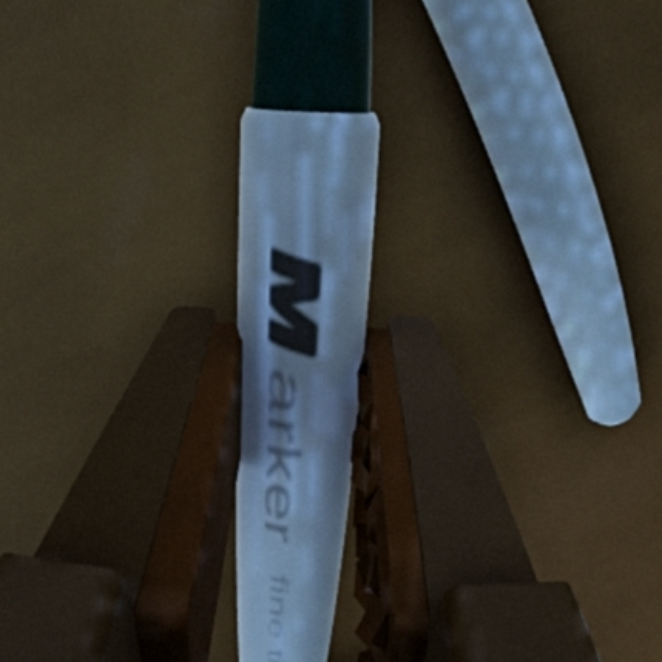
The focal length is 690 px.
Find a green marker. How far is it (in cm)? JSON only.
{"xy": [295, 332], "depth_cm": 5.8}
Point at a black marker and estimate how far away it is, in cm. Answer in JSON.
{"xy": [526, 107], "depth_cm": 7.4}
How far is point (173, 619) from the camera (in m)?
0.035
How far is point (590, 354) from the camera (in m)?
0.082
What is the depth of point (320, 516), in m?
0.064
